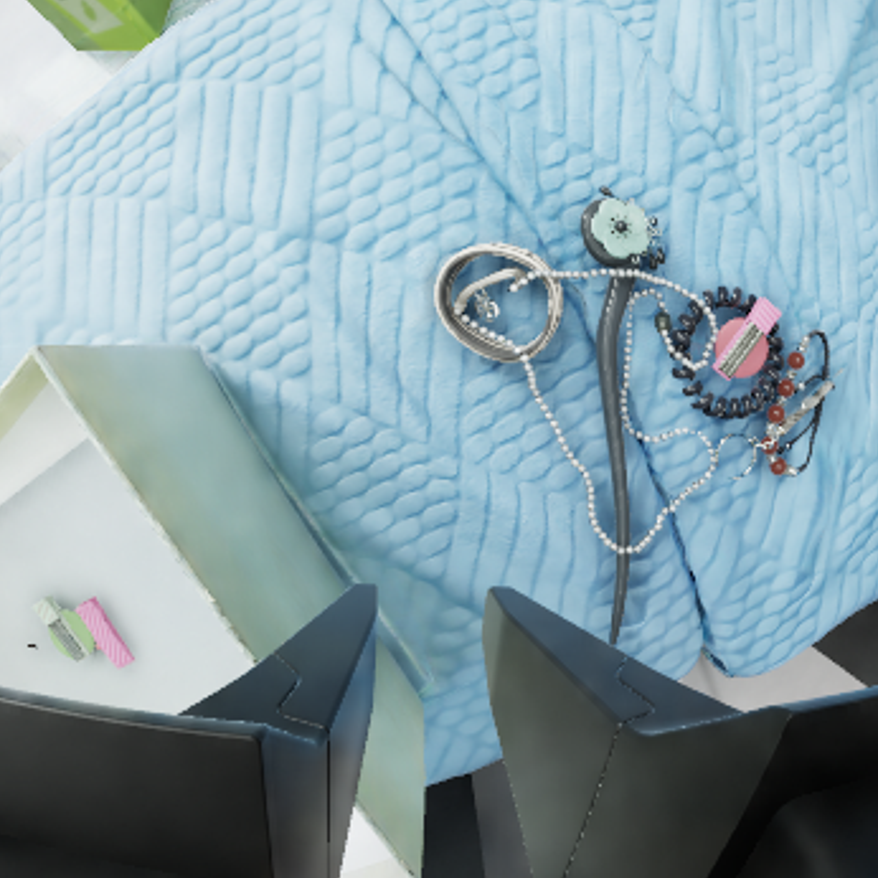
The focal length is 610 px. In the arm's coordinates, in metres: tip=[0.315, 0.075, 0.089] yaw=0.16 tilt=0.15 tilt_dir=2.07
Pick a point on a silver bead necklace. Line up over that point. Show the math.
Silver bead necklace: pixel (524, 280)
Where the gripper would land: (417, 485)
Offset right in the image ≈ 0.035 m
Offset up in the image ≈ 0.078 m
Image right, in the arm's axes = (cos(yaw), sin(yaw)) = (cos(0.16), sin(0.16)) = (0.987, 0.159)
Image up, in the arm's axes = (-sin(yaw), cos(yaw)) = (-0.159, 0.987)
Move = offset right × image right + offset up × image up = 0.035 × (0.987, 0.159) + 0.078 × (-0.159, 0.987) = (0.022, 0.083) m
New position = tip + move = (0.315, 0.075) + (0.022, 0.083) = (0.337, 0.158) m
Length of the move = √(0.022² + 0.083²) = 0.086 m
Lined up before moving (within 0.02 m)? 0.086 ≥ 0.02, so no
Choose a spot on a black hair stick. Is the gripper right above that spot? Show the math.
Black hair stick: pixel (605, 364)
Where the gripper would land: (417, 485)
Offset right in the image ≈ 0.070 m
Offset up in the image ≈ 0.051 m
Image right, in the arm's axes = (cos(yaw), sin(yaw)) = (cos(0.16), sin(0.16)) = (0.987, 0.159)
Image up, in the arm's axes = (-sin(yaw), cos(yaw)) = (-0.159, 0.987)
Move = offset right × image right + offset up × image up = 0.070 × (0.987, 0.159) + 0.051 × (-0.159, 0.987) = (0.061, 0.061) m
New position = tip + move = (0.315, 0.075) + (0.061, 0.061) = (0.376, 0.136) m
Length of the move = √(0.061² + 0.061²) = 0.086 m
Lined up (within 0.02 m)? 0.086 ≥ 0.02, so no
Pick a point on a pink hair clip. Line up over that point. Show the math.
Pink hair clip: pixel (739, 338)
Where the gripper would land: (417, 485)
Offset right in the image ≈ 0.128 m
Offset up in the image ≈ 0.066 m
Image right, in the arm's axes = (cos(yaw), sin(yaw)) = (cos(0.16), sin(0.16)) = (0.987, 0.159)
Image up, in the arm's axes = (-sin(yaw), cos(yaw)) = (-0.159, 0.987)
Move = offset right × image right + offset up × image up = 0.128 × (0.987, 0.159) + 0.066 × (-0.159, 0.987) = (0.116, 0.085) m
New position = tip + move = (0.315, 0.075) + (0.116, 0.085) = (0.431, 0.160) m
Length of the move = √(0.116² + 0.085²) = 0.144 m
Lined up before moving (within 0.02 m)? 0.144 ≥ 0.02, so no
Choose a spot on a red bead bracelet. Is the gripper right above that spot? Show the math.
Red bead bracelet: pixel (790, 389)
Where the gripper would land: (417, 485)
Offset right in the image ≈ 0.156 m
Offset up in the image ≈ 0.049 m
Image right, in the arm's axes = (cos(yaw), sin(yaw)) = (cos(0.16), sin(0.16)) = (0.987, 0.159)
Image up, in the arm's axes = (-sin(yaw), cos(yaw)) = (-0.159, 0.987)
Move = offset right × image right + offset up × image up = 0.156 × (0.987, 0.159) + 0.049 × (-0.159, 0.987) = (0.146, 0.073) m
New position = tip + move = (0.315, 0.075) + (0.146, 0.073) = (0.461, 0.148) m
Length of the move = √(0.146² + 0.073²) = 0.163 m
Lined up (within 0.02 m)? 0.163 ≥ 0.02, so no
